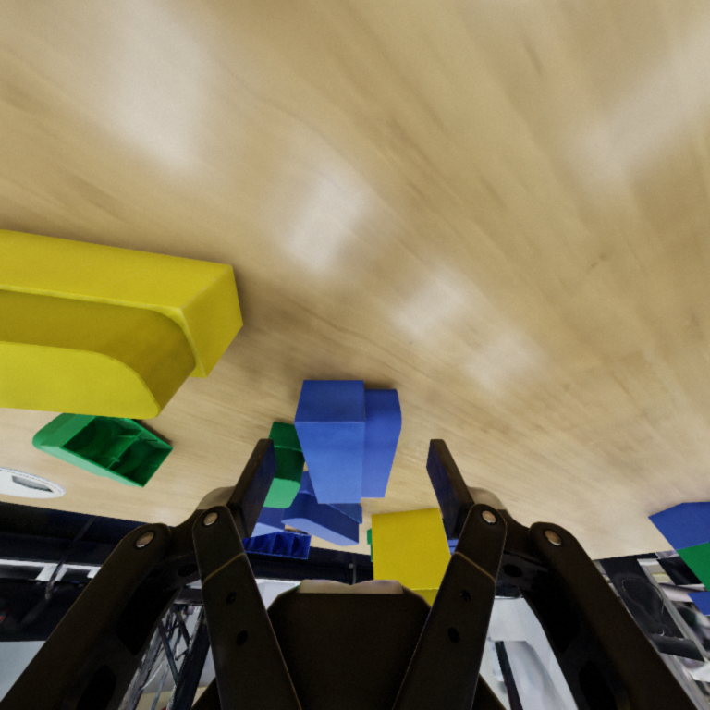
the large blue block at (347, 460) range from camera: 15 cm
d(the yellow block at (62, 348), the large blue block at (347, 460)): 13 cm
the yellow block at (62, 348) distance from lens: 5 cm
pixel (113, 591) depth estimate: 6 cm
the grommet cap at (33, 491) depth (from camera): 26 cm
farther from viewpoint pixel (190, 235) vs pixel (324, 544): Pixel (324, 544)
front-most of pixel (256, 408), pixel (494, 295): Pixel (494, 295)
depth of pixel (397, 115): 7 cm
